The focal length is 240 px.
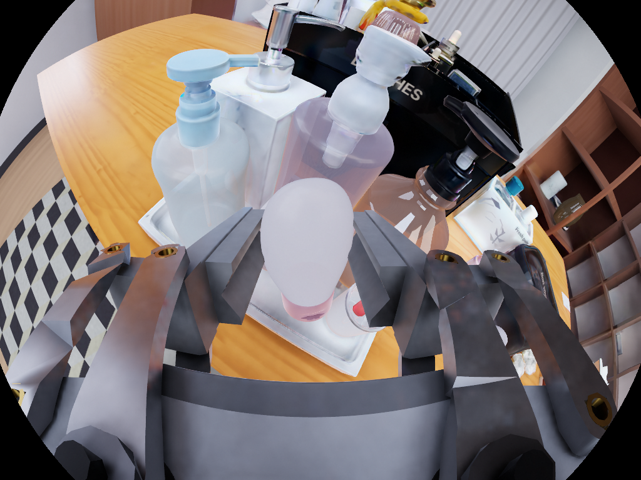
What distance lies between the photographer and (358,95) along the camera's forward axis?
116mm

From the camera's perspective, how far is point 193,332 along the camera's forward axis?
0.164 ft

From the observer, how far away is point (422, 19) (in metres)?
0.14

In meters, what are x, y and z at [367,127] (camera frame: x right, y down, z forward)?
(0.029, -0.069, 0.131)

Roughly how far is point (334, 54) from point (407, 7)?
0.299 feet

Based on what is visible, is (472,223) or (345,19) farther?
(472,223)

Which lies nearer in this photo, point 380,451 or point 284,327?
point 380,451

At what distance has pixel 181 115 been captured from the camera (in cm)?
10.0

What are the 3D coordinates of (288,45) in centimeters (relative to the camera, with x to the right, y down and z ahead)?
(-3.5, -21.7, 19.9)

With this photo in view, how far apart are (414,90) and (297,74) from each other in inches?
5.23

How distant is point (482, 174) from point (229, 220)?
0.25 metres

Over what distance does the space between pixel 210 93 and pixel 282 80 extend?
0.214ft

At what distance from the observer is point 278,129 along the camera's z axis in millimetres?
145

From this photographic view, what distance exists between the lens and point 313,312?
12.7 cm

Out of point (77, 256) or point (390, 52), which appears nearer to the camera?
point (390, 52)

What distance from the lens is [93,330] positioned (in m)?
0.61

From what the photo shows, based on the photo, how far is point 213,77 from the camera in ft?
0.27
